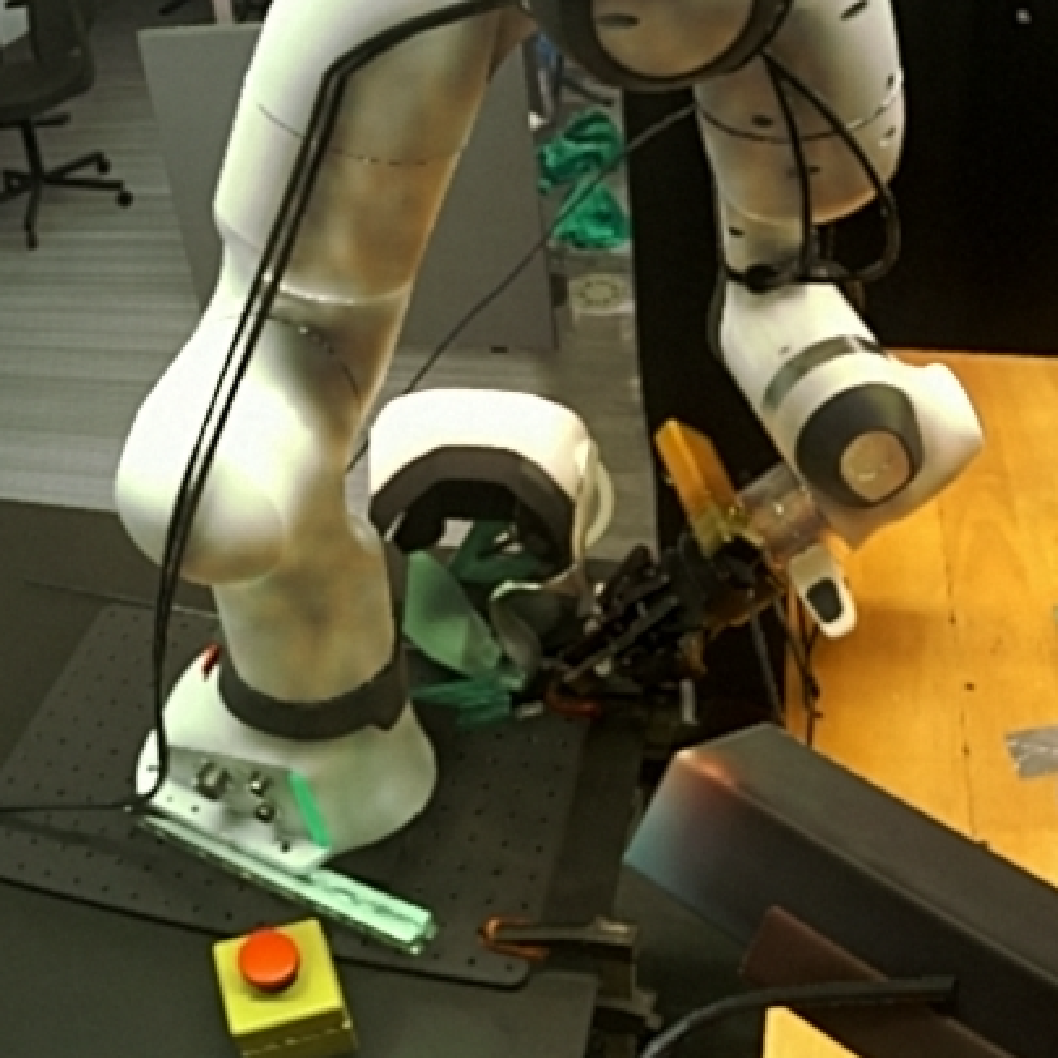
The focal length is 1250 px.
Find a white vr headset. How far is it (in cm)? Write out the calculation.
Pixel: (419, 442)
Opposite edges: (464, 673), (489, 392)
Size in pixels = sqrt((489 - 464)**2 + (673 - 392)**2) = 282 px
Actual size ~ 22.7 cm
Depth = focal length * actual size / size in pixels = 1250 * 22.7 / 282 = 100.6 cm
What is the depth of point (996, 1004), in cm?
23.2
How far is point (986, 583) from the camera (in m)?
1.04
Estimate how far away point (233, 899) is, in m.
0.83
